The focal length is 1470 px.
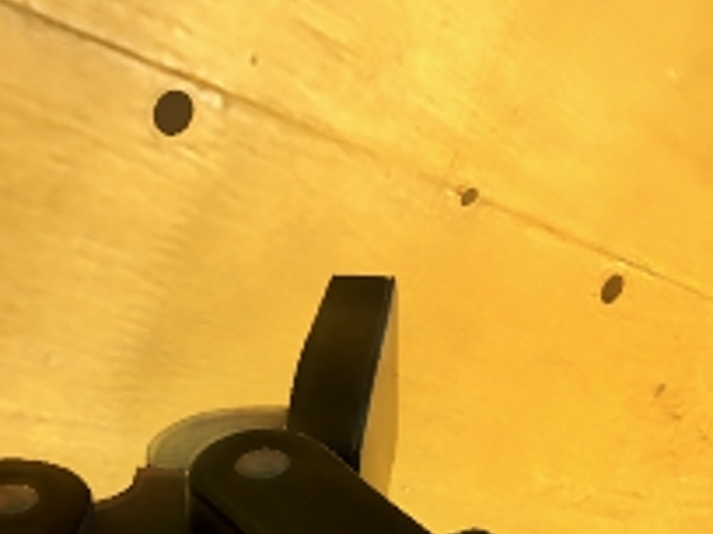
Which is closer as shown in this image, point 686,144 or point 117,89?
point 117,89

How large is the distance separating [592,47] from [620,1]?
0.047ft

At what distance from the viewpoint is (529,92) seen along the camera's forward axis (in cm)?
37.0

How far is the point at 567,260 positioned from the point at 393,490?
0.258 feet

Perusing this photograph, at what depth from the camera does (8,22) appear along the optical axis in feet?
0.93

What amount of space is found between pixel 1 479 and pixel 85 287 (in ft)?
0.65

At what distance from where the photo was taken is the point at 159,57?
0.996 feet

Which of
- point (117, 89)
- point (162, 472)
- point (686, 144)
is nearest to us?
point (162, 472)

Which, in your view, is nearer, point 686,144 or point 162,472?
point 162,472

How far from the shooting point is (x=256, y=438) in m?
0.12

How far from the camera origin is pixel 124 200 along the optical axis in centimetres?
31.0

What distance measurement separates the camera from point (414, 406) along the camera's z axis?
0.38 meters

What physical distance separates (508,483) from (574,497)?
0.106ft

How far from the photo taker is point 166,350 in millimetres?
330

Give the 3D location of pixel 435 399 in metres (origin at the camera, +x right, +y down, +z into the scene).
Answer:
(0.021, 0.035, 0.388)

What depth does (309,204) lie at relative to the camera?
1.115ft

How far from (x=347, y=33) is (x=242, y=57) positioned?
27 mm

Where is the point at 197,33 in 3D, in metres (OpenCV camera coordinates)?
(-0.032, -0.048, 0.307)

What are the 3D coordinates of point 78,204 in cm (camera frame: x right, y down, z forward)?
(-5.6, -1.3, 30.4)

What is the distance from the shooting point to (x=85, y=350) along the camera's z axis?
31.8 cm

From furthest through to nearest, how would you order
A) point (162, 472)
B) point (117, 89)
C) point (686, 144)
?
1. point (686, 144)
2. point (117, 89)
3. point (162, 472)

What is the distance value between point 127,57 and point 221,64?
0.02 m
